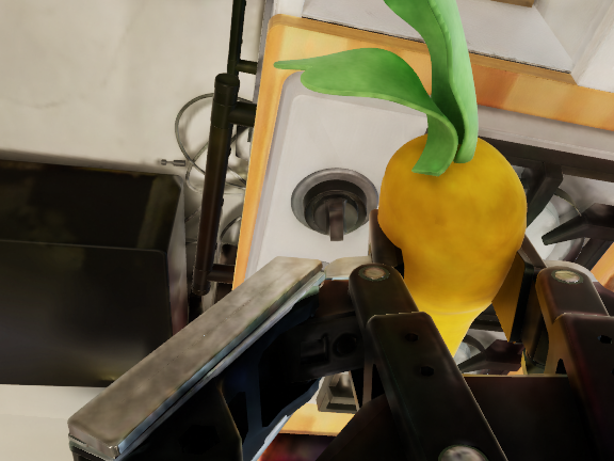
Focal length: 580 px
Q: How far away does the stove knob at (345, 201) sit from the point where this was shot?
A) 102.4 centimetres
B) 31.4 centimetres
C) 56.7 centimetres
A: B)
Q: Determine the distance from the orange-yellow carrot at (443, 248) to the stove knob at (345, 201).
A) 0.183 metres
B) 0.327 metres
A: A)
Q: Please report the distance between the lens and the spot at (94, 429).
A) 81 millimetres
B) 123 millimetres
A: A)
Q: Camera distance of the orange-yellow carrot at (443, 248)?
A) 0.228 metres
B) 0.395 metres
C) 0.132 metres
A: C)
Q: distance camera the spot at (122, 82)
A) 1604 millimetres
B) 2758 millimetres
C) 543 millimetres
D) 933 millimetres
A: D)
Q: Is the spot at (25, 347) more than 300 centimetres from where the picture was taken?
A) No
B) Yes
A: A)
